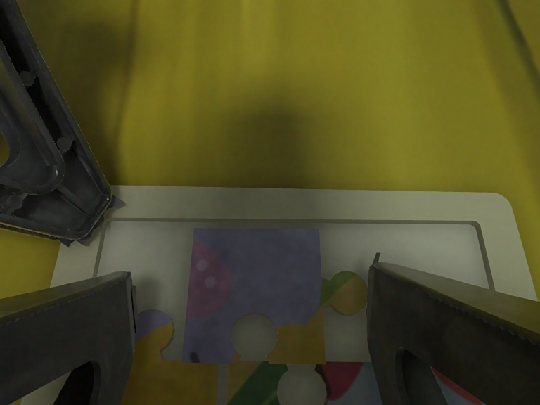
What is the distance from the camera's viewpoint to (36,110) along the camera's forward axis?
8.0 centimetres

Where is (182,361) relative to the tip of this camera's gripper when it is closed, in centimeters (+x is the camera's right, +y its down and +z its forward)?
(-1.4, 1.4, 0.3)

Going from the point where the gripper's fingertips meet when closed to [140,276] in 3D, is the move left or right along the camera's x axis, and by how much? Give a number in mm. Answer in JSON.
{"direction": "left", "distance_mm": 26}

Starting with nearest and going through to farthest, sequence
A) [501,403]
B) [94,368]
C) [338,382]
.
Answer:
[501,403]
[94,368]
[338,382]

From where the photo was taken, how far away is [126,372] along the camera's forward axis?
0.073 metres

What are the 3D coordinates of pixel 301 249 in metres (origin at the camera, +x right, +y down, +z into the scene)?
(0.007, 0.011, 0.094)

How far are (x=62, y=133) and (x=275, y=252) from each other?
0.054 meters

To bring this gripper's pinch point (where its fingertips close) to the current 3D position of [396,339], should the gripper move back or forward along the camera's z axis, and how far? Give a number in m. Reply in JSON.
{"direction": "back", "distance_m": 0.019}

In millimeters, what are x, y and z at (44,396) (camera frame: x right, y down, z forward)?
(-44, 38, 81)

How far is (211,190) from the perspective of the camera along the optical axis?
0.332 ft

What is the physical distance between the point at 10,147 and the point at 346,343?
0.082 meters

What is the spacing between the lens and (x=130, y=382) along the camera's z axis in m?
0.082

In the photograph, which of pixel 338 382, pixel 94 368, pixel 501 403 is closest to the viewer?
pixel 501 403

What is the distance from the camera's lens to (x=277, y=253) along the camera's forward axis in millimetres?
94

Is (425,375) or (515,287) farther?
(515,287)

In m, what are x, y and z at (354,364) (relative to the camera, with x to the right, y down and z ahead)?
(0.017, 0.033, 0.083)

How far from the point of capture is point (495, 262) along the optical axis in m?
0.093

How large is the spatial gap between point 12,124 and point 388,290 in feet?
0.258

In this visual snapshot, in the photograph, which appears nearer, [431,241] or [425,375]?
[425,375]

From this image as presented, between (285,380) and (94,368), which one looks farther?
(285,380)

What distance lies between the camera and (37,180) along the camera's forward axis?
0.283 ft

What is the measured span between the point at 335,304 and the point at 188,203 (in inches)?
1.65

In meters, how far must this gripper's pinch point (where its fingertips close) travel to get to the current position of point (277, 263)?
0.014

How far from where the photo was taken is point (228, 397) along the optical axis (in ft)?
0.264

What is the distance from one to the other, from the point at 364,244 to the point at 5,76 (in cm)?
8.2

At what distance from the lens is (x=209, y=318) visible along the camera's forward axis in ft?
0.287
